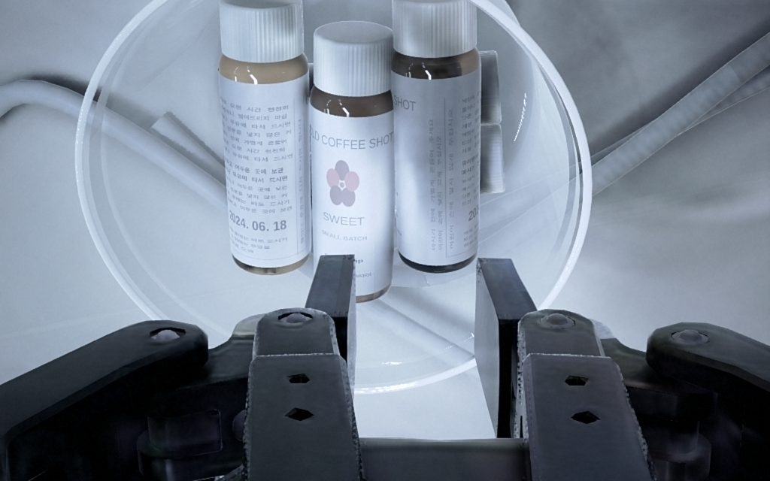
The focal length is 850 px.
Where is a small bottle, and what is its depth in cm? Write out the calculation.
Position in the image: (438, 150)
Endpoints: (394, 136), (480, 136)
Size in pixels = 480 - 394 = 86 px
Actual size ≈ 2.3 cm
Depth = focal length · actual size / size in pixels = 850 · 2.3 / 86 = 22.7 cm
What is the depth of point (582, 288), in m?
0.296
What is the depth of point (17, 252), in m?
0.310
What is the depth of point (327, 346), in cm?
11.8
